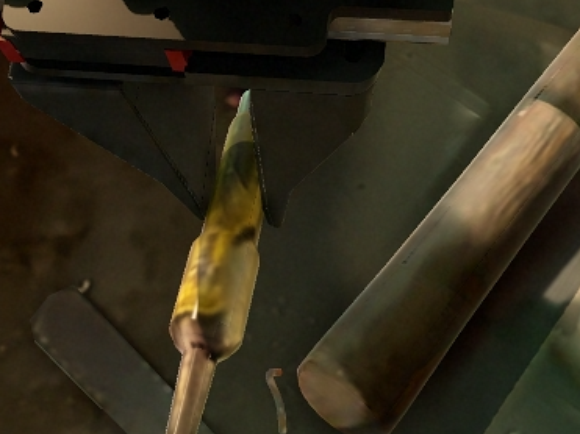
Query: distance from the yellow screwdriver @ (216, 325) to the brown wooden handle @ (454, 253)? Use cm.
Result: around 14.6 centimeters
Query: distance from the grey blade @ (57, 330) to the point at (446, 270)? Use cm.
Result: around 13.7 centimeters
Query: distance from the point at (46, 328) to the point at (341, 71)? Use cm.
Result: around 22.1 centimeters
